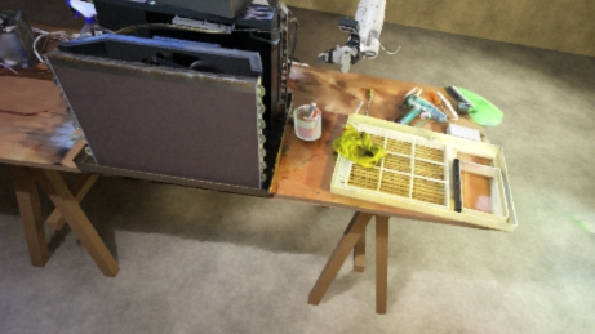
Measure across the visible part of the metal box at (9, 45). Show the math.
True size ≈ 19.3 cm
Edges: (9, 10), (9, 66)
Size in the image = 66 - 10 = 56 px
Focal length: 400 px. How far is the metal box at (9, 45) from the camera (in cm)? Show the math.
Distance = focal length * true size / size in the image = 400 * 19.3 / 56 = 137.9 cm
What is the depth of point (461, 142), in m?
1.402
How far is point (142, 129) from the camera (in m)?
1.005
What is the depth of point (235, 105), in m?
0.931
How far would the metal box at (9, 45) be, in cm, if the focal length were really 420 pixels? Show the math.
Distance = focal length * true size / size in the image = 420 * 19.3 / 56 = 144.8 cm
